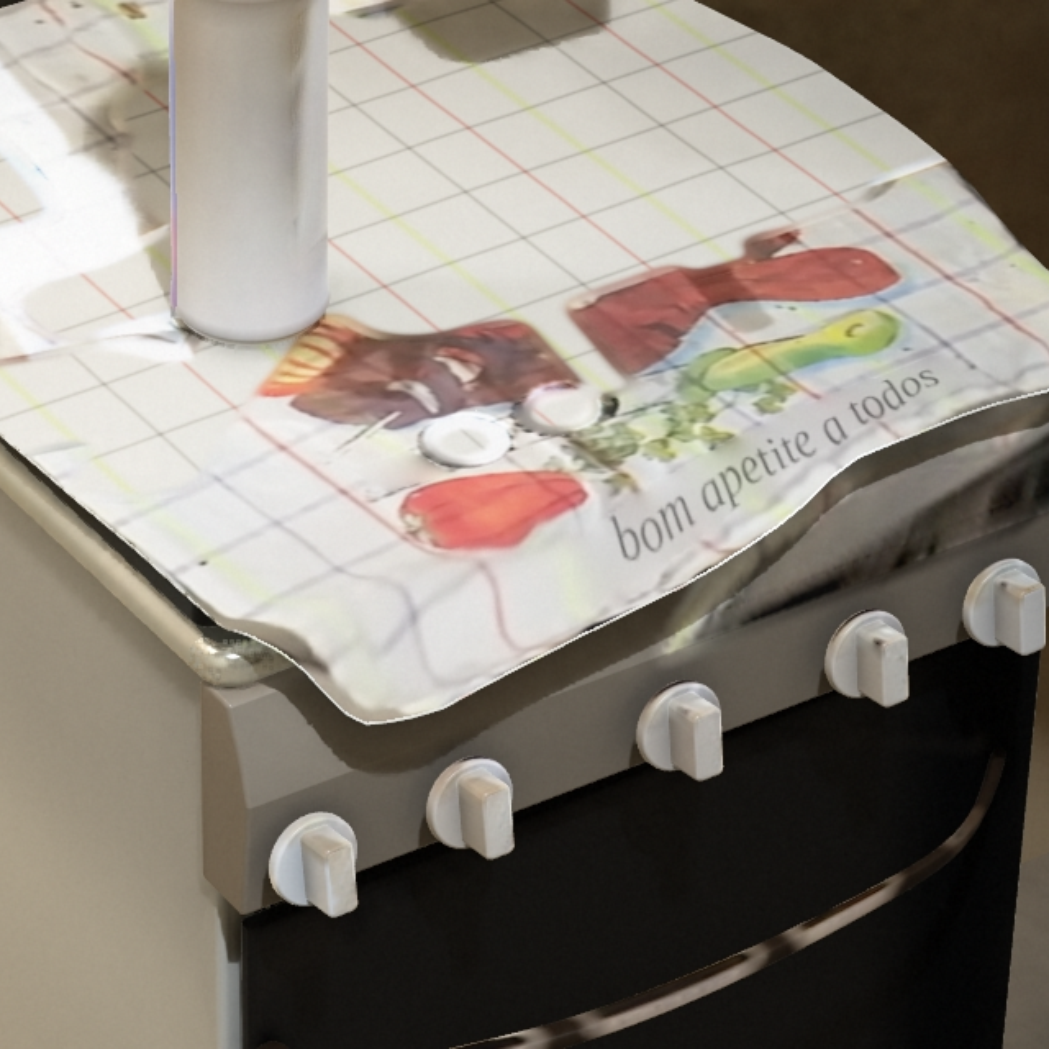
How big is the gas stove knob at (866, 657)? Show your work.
Real size ≈ 3.5 cm
Opposite edges: (866, 609), (866, 696)
Size in the image = 696 − 609 = 87 px
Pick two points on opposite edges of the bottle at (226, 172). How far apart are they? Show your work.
Real size ≈ 6.1 cm
Opposite edges: (170, 173), (327, 172)
Size in the image = √((327 − 170)² + (173 − 172)²) = 157 px
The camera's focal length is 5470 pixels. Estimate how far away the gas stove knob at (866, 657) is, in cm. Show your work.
Distance = focal length × real size / size in the image = 5470 × 3.5 / 87 = 220.1 cm
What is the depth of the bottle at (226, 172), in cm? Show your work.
Distance = focal length × real size / size in the image = 5470 × 6.1 / 157 = 212.5 cm
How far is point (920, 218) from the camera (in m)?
2.244
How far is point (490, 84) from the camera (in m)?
2.334
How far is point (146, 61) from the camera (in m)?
2.351
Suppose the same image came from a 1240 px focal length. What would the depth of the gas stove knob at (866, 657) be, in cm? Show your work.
Distance = focal length × real size / size in the image = 1240 × 3.5 / 87 = 49.9 cm
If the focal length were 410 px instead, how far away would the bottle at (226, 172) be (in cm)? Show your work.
Distance = focal length × real size / size in the image = 410 × 6.1 / 157 = 15.9 cm
